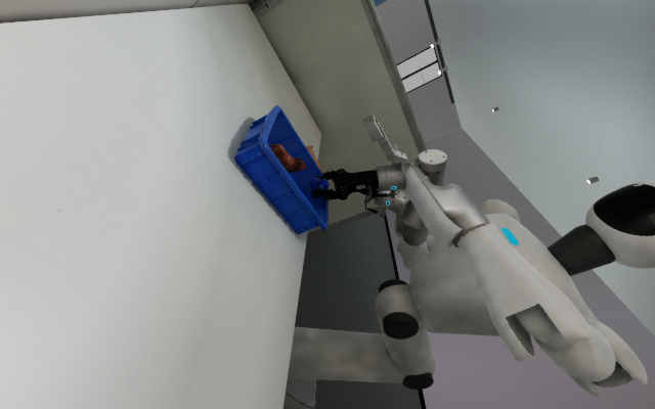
what depth is the spot at x=649, y=188 at
A. 60.7 cm
B. 104.0 cm
C. 20.7 cm
D. 35.4 cm
=> A. 60.7 cm
I want the depth gap: how far behind the spot at x=241, y=194 is the spot at x=382, y=301?
A. 20.1 cm
B. 36.5 cm
=> B. 36.5 cm
Is the spot at x=145, y=100 further back in the scene than the spot at x=70, y=166?
A. No
B. Yes
=> B. Yes
Estimate depth: the spot at x=8, y=353.
A. 27.4 cm
B. 18.2 cm
=> B. 18.2 cm
Could you estimate how far the spot at x=288, y=269 is from the camera?
A. 53.2 cm
B. 100.2 cm
=> A. 53.2 cm
